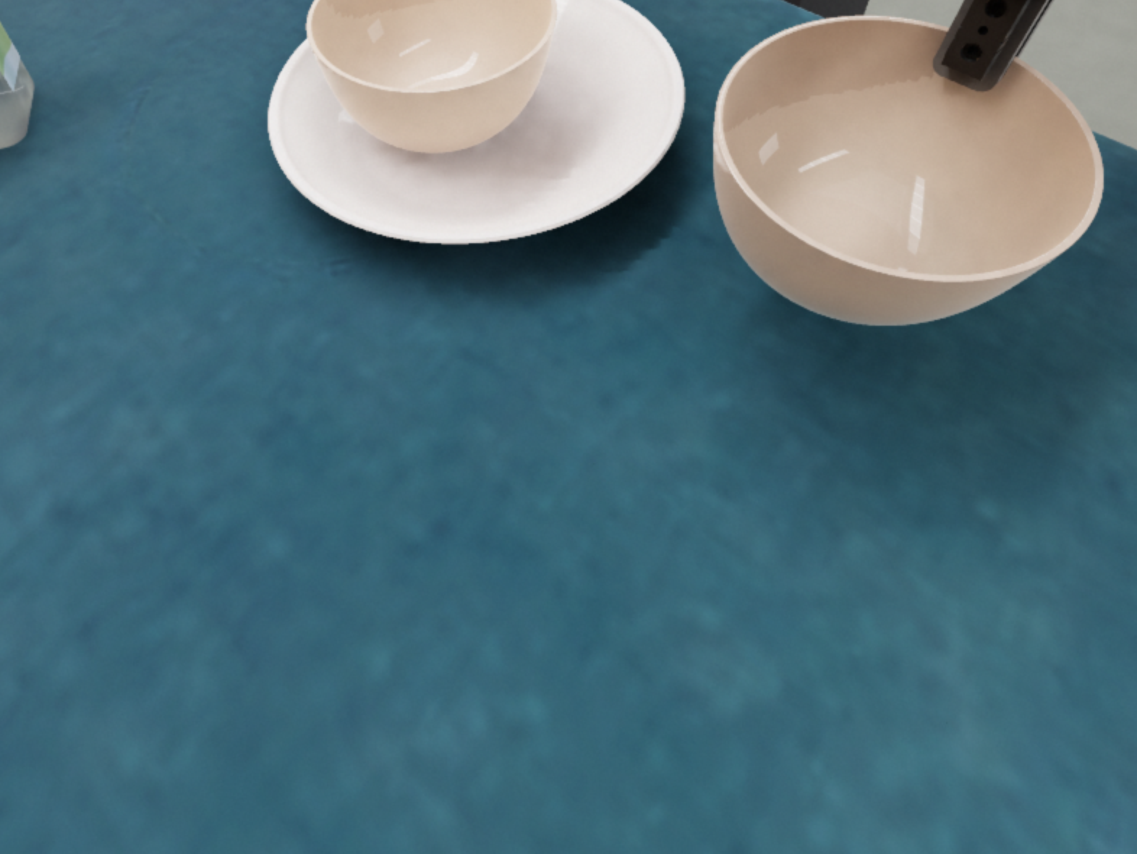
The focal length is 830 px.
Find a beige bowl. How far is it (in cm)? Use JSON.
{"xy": [826, 141], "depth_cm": 32.8}
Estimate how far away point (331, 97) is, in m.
0.436
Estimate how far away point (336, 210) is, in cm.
36.1
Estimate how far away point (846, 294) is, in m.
0.255
